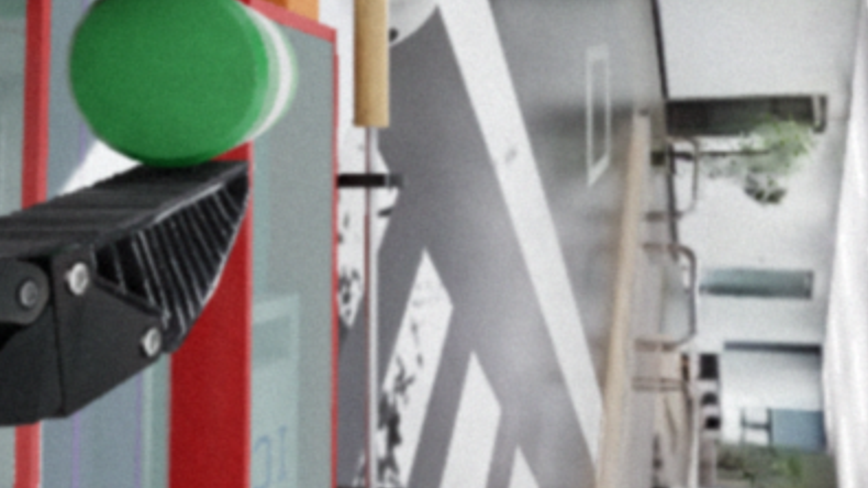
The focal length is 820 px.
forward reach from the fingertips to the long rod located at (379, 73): 0.267 metres
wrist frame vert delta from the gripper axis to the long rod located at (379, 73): 0.006 metres down
